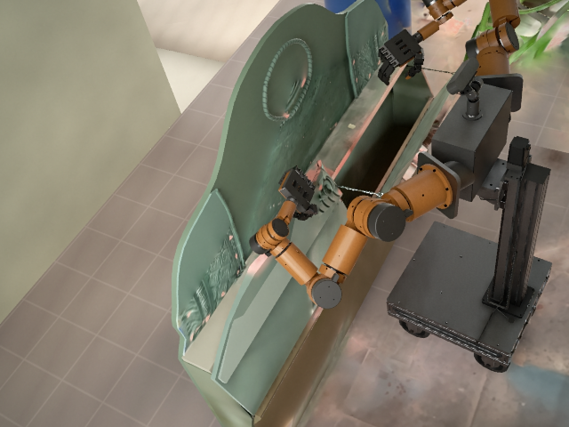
true distance the spot at pixel [429, 120] to the spot at pixel [380, 353] = 122 centimetres
camera range to the spot at pixel [338, 263] = 219 centimetres
distance from camera to the spot at pixel [319, 424] = 317 centimetres
the spot at pixel [428, 252] depth value = 321 centimetres
farther one between the spot at pixel [434, 360] and the spot at pixel [244, 172] = The spot at pixel [434, 360]
camera-to-spot at pixel [429, 120] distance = 300 centimetres
the spot at pixel [319, 424] ↔ the spot at pixel [434, 360] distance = 66 centimetres
